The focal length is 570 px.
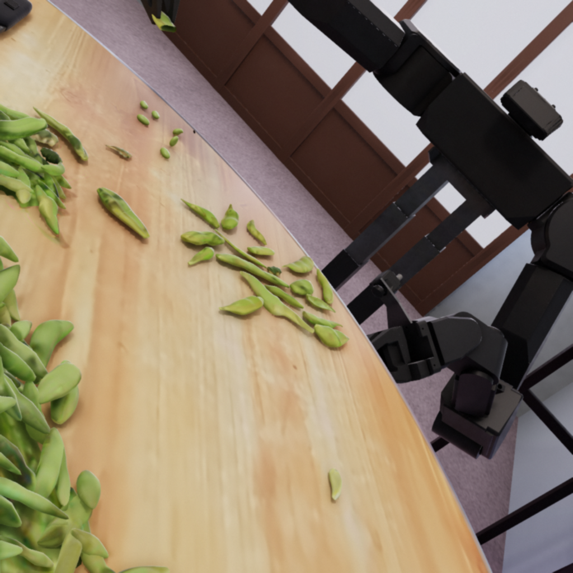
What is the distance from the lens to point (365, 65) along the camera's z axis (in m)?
0.981

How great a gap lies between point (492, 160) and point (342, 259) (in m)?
0.385

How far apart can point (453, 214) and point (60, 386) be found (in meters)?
0.981

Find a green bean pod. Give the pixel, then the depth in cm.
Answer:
(240,304), 45.3 cm

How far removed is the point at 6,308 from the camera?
30.0cm

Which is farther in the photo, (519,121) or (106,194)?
(519,121)

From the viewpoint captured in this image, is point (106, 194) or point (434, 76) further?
point (434, 76)

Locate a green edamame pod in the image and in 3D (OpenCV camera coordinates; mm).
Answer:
[116,201], at (-128, -64, 430)

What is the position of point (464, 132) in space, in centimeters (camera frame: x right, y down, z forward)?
(30.1, -26.1, 96.5)

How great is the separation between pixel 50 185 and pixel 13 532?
9.26 inches

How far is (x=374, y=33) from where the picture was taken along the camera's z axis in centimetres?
93.0

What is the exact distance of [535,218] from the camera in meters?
0.974

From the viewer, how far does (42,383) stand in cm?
26.2

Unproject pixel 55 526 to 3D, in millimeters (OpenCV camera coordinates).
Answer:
(-97, 100, 239)

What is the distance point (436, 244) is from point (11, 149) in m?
0.911

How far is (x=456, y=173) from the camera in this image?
1106 millimetres

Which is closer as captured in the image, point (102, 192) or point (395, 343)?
point (102, 192)

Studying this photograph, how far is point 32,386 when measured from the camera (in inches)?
10.08

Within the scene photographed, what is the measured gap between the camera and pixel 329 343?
0.516 metres
